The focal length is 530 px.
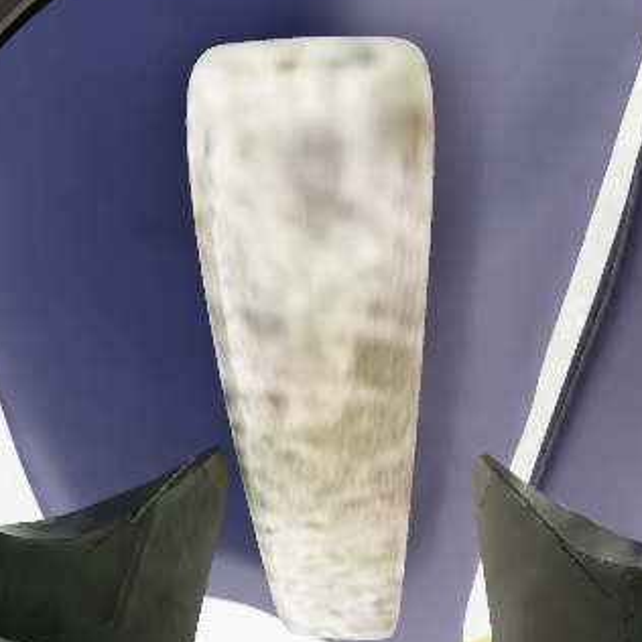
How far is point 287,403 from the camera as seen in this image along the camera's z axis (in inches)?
5.10

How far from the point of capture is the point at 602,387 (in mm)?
164

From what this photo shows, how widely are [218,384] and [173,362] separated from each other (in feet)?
0.06

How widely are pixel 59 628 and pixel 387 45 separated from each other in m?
0.11

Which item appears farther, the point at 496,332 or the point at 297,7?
the point at 496,332

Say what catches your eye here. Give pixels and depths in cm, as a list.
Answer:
- mottled rectangular block (305, 129): 9.7 cm

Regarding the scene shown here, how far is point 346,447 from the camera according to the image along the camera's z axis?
0.444ft

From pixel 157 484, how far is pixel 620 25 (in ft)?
0.53

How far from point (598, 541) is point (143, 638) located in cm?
9.0

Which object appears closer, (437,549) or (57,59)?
(57,59)

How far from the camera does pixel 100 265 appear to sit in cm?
15.8

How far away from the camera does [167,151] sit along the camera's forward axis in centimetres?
14.0

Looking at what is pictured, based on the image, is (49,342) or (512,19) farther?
(49,342)

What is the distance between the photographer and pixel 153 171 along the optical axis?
14.3cm

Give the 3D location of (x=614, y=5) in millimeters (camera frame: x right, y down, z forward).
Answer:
(72, -86, 106)

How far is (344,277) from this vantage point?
111 millimetres

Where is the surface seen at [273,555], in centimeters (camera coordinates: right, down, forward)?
(-1.7, 7.8, 16.4)

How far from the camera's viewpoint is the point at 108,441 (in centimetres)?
19.6
